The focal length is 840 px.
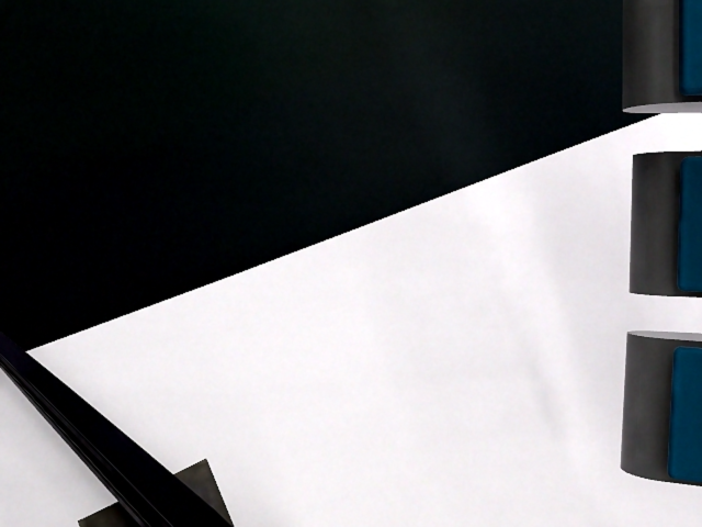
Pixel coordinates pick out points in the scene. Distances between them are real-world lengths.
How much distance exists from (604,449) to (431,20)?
0.094 metres

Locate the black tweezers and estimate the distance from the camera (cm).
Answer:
[129, 477], 11.1 cm

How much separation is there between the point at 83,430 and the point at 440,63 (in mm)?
102

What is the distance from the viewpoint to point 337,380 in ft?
0.456

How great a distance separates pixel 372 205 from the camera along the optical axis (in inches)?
6.02

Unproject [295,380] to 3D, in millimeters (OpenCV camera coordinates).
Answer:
(-9, 19, 135)

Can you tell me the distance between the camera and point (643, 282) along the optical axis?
143mm

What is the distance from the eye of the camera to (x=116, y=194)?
127 mm

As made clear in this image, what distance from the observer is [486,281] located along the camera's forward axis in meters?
0.162

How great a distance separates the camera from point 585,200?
0.599 feet

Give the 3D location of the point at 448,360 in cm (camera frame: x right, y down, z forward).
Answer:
(1.8, 1.8, 15.3)

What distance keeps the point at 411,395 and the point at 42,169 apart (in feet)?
0.233

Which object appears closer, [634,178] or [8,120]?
[8,120]

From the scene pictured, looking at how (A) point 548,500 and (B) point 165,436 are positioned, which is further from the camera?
(A) point 548,500

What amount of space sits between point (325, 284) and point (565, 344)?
0.186 ft

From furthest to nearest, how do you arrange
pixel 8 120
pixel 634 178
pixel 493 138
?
pixel 493 138 > pixel 634 178 > pixel 8 120

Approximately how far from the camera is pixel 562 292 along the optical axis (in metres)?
0.172

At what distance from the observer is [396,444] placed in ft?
0.469
